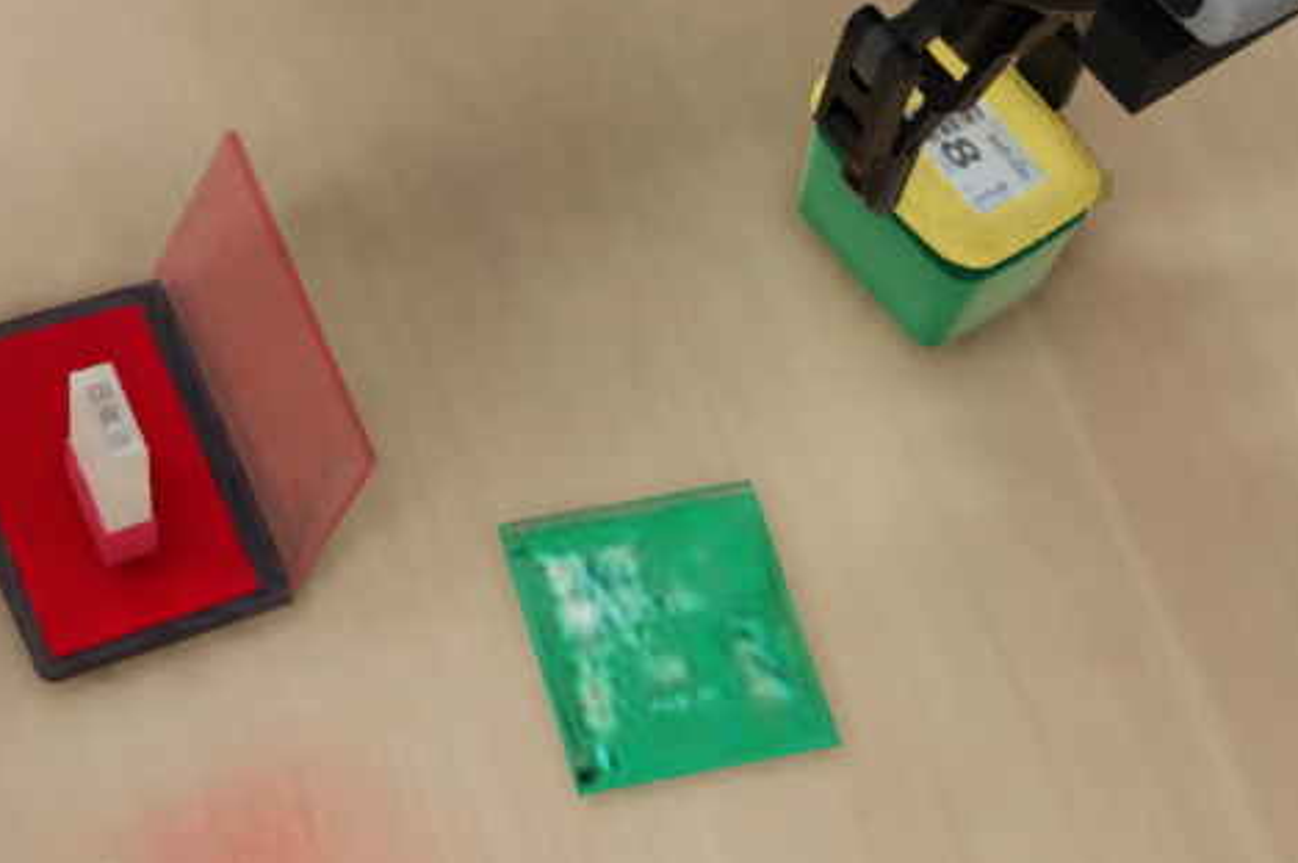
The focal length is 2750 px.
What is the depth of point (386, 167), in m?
0.98
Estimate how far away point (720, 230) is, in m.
0.99
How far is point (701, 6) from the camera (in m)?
1.04
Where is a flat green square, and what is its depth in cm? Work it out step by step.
Position in the image: (687, 598)
Edges: (540, 674), (791, 597)
Apparent span = √((791 - 540)² + (674 - 597)²) = 263 px
True span ≈ 9.0 cm
Depth = focal length · true span / apparent span = 2750 · 9.0 / 263 = 94.1 cm
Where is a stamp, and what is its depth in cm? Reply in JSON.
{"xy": [106, 488], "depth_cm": 83.3}
